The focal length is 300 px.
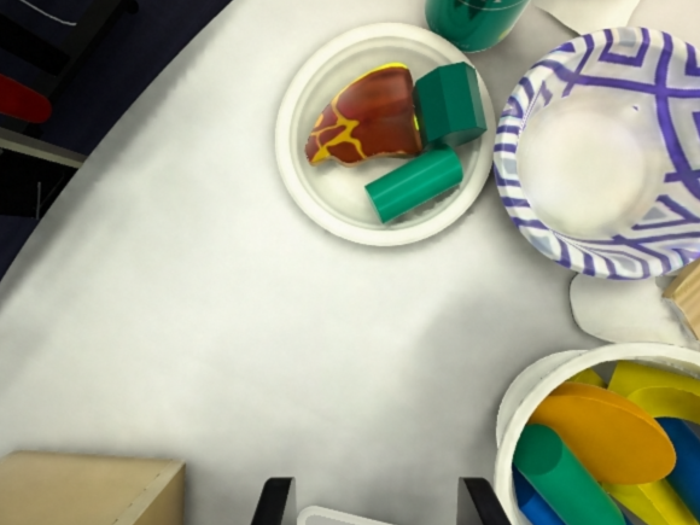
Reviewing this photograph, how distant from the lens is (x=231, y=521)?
238 millimetres

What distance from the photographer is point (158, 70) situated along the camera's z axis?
3.226ft

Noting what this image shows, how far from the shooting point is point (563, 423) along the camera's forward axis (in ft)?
0.558

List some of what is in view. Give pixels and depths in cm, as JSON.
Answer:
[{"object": "green cylinder block", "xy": [402, 194], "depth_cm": 18.6}]

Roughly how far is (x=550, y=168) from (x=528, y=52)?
0.283 feet

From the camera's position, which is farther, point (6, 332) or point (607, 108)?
point (6, 332)

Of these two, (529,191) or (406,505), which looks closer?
(529,191)

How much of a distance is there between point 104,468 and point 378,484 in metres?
0.199

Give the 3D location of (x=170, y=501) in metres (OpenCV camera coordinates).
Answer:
(-0.124, 0.166, 0.222)

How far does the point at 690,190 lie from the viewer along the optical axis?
181 millimetres

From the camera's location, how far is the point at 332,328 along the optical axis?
22.4 cm

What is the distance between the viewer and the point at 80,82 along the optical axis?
100.5 centimetres

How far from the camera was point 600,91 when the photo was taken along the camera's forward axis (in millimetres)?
192

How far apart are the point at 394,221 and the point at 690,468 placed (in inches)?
8.49

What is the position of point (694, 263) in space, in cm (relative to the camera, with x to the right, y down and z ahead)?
(23.9, -0.1, 19.8)

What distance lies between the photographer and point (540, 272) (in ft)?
0.692

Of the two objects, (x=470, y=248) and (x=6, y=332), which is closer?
(x=470, y=248)

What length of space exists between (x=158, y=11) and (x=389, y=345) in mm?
1360
